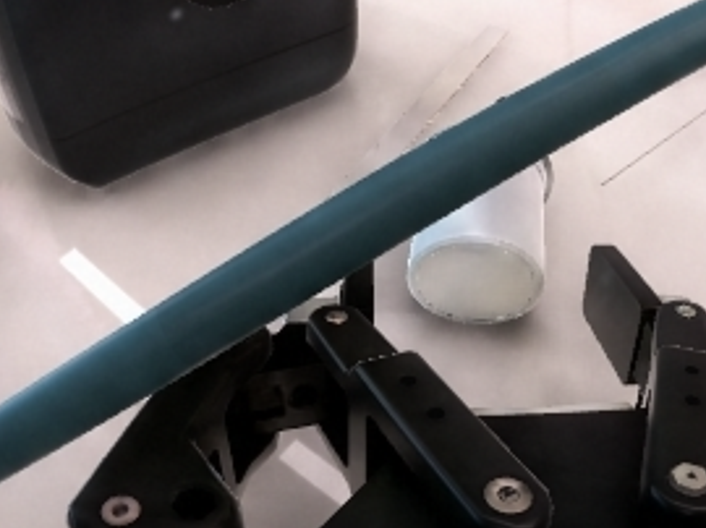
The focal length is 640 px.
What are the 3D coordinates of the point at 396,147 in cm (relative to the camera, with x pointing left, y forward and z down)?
(-1.6, 24.4, -4.5)

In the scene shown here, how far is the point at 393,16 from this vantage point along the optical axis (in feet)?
1.060

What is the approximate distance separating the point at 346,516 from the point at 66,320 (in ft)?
0.480

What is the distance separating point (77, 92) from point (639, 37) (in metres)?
0.179

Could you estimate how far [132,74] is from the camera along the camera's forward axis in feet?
0.666

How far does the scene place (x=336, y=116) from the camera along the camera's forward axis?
0.859 feet

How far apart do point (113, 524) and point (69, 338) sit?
0.129 m

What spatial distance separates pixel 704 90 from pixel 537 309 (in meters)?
0.177

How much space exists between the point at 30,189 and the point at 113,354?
0.202 metres

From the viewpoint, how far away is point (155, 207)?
22.7 centimetres

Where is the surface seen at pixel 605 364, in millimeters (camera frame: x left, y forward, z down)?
(-74, 178, 30)

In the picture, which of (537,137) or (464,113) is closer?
(537,137)

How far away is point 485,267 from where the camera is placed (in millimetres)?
169

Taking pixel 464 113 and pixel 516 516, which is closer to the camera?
pixel 516 516

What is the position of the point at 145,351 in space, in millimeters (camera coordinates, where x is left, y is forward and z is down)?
(23, 69, 10)

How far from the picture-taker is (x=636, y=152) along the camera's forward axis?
244mm

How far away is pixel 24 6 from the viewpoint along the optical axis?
0.163 meters

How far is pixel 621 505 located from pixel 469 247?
94 mm

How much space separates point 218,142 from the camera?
0.827ft

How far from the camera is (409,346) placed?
0.185m
